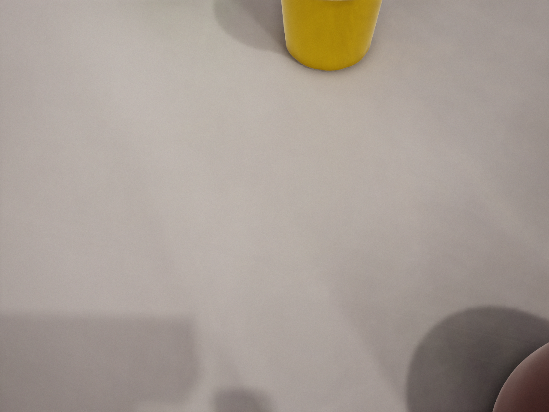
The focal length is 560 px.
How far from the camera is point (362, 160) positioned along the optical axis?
0.923 ft

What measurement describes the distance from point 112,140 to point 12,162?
0.05 metres

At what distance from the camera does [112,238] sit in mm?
261

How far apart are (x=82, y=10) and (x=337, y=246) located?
219 mm

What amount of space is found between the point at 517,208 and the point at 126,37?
0.773 feet

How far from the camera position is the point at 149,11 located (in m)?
0.34

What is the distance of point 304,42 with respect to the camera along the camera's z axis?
0.30 metres

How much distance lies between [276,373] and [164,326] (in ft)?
0.17

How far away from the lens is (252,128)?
11.54 inches

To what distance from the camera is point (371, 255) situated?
0.835ft

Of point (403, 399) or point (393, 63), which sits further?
point (393, 63)

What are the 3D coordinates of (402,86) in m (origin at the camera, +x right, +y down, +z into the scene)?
(0.070, -0.065, 0.305)

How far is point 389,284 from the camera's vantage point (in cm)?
24.7

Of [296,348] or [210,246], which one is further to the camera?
[210,246]

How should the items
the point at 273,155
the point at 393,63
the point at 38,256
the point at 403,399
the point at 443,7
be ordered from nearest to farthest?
the point at 403,399 < the point at 38,256 < the point at 273,155 < the point at 393,63 < the point at 443,7

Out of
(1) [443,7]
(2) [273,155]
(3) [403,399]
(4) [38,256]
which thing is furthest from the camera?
(1) [443,7]

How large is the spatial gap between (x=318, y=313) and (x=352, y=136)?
98 millimetres

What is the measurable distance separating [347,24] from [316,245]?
0.372 feet

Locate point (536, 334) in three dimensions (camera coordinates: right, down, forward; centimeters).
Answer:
(11.0, 5.4, 23.4)

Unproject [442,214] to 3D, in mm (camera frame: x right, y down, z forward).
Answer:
(80, 4, 264)

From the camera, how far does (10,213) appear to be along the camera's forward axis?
10.61 inches

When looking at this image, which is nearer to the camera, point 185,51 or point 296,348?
point 296,348

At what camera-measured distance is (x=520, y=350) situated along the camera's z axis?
231mm
